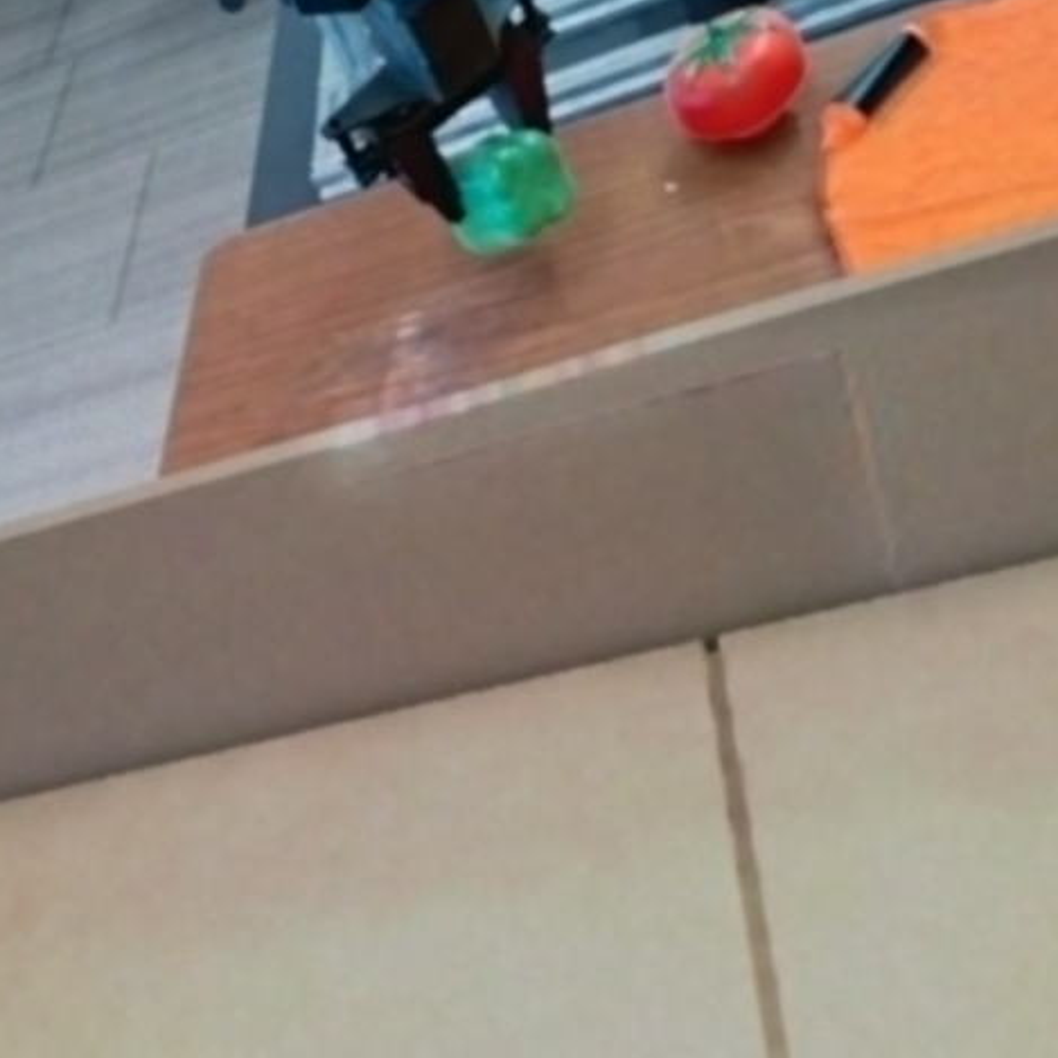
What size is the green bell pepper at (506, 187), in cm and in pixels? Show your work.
Real span ~ 4.3 cm
Endpoints: (462, 204), (563, 167)
Span in pixels = sqrt((563 - 462)**2 + (204 - 167)**2) = 108 px
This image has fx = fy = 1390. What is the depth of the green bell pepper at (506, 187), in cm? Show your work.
Depth = focal length * real span / span in pixels = 1390 * 4.3 / 108 = 55.3 cm
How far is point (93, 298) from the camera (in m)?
2.234
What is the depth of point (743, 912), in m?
0.318
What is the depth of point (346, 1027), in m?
0.334
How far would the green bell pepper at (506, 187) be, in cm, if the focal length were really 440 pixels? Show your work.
Depth = focal length * real span / span in pixels = 440 * 4.3 / 108 = 17.5 cm
